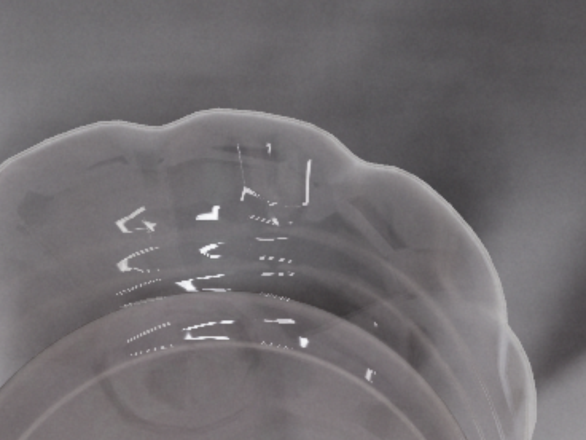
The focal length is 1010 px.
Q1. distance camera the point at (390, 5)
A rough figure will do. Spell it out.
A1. four inches

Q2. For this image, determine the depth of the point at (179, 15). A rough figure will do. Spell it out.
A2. four inches

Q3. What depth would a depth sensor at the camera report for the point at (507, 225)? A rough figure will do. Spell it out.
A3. five inches

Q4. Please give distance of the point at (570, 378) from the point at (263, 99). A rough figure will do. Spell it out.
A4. three inches

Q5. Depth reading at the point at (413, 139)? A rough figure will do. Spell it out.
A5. four inches

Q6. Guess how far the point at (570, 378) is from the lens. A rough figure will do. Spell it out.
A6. six inches

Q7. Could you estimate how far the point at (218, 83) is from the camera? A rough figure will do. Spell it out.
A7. four inches

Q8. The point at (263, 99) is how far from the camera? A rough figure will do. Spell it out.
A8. four inches

